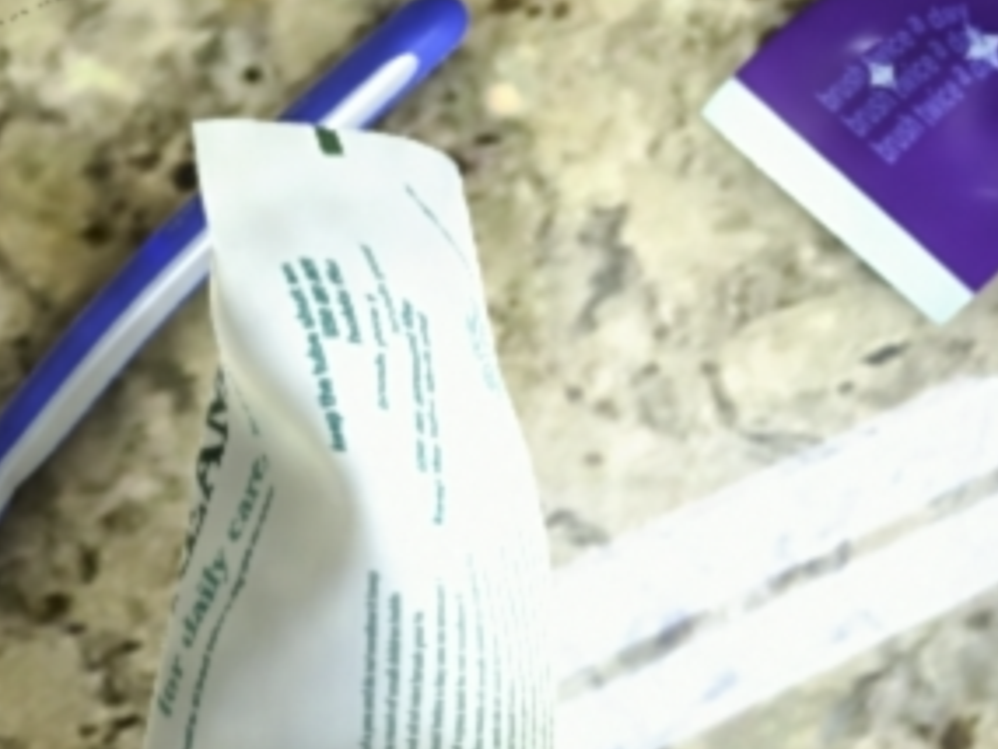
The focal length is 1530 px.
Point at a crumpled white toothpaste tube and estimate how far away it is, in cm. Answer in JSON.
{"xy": [320, 523], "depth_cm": 13.7}
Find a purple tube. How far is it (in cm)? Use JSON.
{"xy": [919, 75], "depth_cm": 23.2}
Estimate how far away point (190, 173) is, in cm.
22.8
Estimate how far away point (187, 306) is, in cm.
22.9
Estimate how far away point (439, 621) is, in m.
0.133
